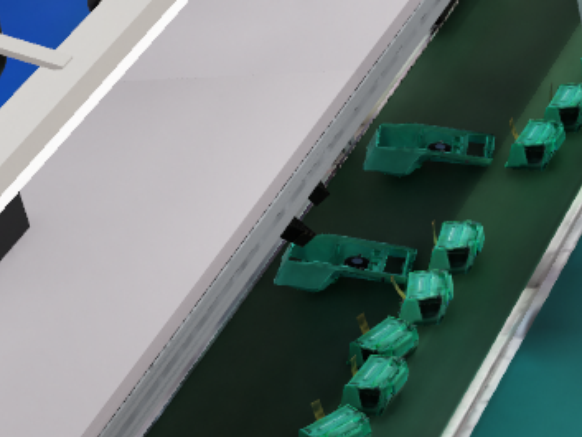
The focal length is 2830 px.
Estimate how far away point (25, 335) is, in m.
2.87
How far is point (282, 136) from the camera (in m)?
3.15
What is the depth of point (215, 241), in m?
2.96
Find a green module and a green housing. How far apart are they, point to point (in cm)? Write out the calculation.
Green module: at (424, 294), depth ≈ 371.1 cm
Green housing: at (307, 274), depth ≈ 385.3 cm
Offset across the image ≈ 15.6 cm
Depth offset = 385.3 - 371.1 = 14.2 cm
Distance = √(offset across the image² + depth offset²) = √(15.6² + 14.2²) = 21.1 cm
